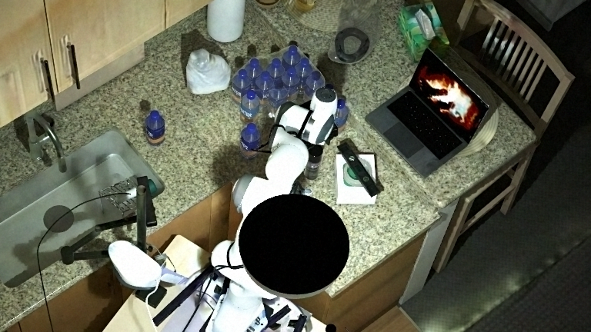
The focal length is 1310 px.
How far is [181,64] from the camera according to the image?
15.824 ft

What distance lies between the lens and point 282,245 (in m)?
2.684

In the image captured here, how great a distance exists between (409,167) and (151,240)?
0.953 m

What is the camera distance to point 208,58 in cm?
456.8

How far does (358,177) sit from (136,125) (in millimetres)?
827

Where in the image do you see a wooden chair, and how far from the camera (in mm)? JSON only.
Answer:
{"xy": [568, 77], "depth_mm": 4660}

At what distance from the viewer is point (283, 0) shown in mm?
4850

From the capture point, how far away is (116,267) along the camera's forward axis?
13.481 ft

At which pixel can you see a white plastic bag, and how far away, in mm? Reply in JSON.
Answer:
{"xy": [203, 64], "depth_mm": 4570}

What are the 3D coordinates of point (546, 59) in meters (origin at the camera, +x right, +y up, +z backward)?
(0.910, 0.386, -4.730)

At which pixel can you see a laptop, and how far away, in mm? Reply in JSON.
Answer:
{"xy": [436, 101], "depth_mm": 4624}

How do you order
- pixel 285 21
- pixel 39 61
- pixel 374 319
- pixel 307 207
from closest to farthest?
pixel 307 207
pixel 39 61
pixel 285 21
pixel 374 319

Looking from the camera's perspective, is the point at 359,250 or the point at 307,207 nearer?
the point at 307,207

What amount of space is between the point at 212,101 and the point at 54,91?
0.864m

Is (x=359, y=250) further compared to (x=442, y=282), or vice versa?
(x=442, y=282)

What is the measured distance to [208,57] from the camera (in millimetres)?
4569

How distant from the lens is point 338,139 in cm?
472.1

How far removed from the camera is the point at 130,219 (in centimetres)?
420.0

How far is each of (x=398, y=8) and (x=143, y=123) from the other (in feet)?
3.426

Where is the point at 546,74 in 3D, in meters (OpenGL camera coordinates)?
(1.147, 0.416, -5.964)
